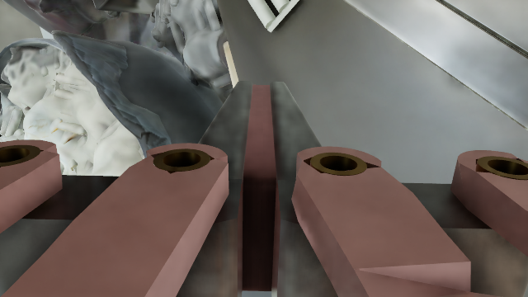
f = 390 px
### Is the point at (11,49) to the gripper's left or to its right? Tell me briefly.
Left, as far as I can tell.

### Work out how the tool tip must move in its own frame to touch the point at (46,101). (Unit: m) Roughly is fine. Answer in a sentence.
The gripper should go 0.18 m left, 0.05 m down and 0.21 m forward.

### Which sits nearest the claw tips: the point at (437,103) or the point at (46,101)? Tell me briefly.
The point at (437,103).

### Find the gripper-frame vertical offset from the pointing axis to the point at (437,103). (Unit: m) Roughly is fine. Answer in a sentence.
It's 0.02 m down in the gripper's frame.

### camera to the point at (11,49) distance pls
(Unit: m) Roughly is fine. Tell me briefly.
About 0.35 m.

